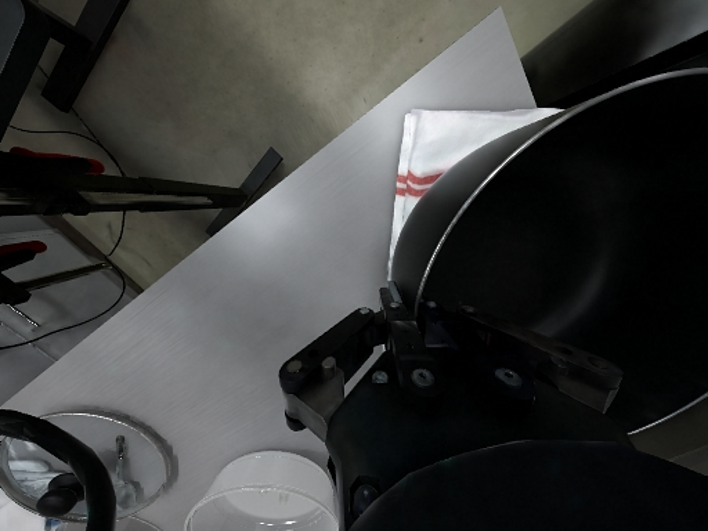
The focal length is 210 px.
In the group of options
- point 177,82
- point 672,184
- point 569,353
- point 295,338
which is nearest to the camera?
point 569,353

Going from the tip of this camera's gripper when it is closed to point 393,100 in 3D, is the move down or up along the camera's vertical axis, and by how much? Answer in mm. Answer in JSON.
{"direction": "up", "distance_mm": 201}

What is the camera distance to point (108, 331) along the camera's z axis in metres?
0.301

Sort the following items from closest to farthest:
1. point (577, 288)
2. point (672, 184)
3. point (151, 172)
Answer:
point (672, 184)
point (577, 288)
point (151, 172)

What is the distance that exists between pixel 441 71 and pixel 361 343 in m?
0.285

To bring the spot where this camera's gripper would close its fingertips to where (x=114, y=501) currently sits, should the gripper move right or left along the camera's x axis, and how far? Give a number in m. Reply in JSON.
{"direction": "left", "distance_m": 0.094}

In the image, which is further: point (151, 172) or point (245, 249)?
point (151, 172)

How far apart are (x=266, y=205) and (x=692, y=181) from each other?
366 millimetres

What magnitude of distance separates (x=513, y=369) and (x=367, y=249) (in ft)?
0.720

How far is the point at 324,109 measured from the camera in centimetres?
100.5

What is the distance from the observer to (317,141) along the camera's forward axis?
3.426ft

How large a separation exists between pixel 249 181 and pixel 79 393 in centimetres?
90.4

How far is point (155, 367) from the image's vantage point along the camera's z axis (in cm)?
32.1

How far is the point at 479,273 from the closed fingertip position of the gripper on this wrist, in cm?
12.0

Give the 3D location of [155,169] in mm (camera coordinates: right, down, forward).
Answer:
(-1005, -487, 1059)

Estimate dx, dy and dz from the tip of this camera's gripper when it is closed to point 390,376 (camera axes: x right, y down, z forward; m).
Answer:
(-0.021, 0.019, -0.090)

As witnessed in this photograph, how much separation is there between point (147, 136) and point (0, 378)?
106.6 centimetres

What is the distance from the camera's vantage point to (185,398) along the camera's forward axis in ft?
1.119

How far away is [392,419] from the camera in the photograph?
61mm

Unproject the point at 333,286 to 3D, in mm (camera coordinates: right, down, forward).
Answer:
(-28, 30, 291)

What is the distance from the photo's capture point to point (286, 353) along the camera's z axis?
321 millimetres

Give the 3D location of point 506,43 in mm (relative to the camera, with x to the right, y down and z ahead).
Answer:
(158, -229, 216)

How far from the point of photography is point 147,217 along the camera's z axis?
1127mm

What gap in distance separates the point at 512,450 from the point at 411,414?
0.113 feet

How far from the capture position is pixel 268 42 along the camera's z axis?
3.032ft

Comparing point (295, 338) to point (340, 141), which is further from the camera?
point (295, 338)

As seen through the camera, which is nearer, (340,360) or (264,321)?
(340,360)
